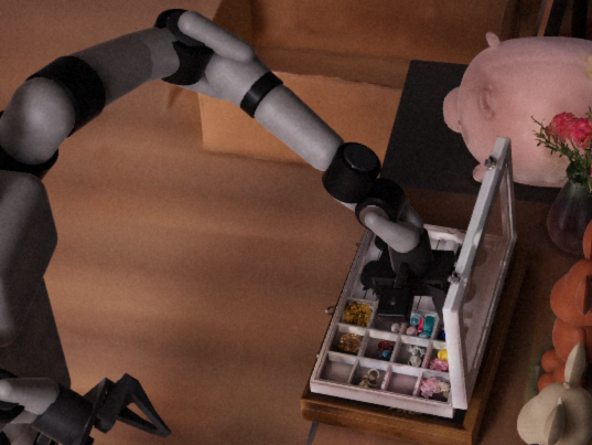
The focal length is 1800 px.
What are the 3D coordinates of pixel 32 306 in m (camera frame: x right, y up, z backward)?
(-0.335, -0.106, -2.285)

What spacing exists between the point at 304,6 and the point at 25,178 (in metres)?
1.923

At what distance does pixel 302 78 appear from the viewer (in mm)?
3657

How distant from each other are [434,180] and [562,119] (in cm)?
32.8

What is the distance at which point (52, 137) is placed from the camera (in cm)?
218.0

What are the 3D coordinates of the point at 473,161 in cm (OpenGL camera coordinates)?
(28.4, 9.7, -286.5)

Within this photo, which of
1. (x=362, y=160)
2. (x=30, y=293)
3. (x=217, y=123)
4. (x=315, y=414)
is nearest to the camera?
(x=30, y=293)

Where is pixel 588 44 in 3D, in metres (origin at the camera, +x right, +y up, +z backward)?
(0.455, 0.277, -2.790)

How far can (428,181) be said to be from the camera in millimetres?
2842

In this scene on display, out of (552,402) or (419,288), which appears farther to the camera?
(419,288)

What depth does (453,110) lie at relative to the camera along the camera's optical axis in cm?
281.7

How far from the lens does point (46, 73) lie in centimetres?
219.0

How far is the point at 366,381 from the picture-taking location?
8.096 ft

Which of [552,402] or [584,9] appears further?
[584,9]

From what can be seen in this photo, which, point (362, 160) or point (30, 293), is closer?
point (30, 293)

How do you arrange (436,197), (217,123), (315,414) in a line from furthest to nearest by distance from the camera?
(217,123) > (436,197) > (315,414)

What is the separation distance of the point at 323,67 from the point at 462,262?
1779 millimetres

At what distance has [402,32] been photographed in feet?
13.153

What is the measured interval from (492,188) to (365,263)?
29.5cm

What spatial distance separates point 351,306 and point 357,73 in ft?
5.014

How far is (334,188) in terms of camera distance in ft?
7.692

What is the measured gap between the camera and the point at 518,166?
8.994ft

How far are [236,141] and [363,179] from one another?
5.104 ft
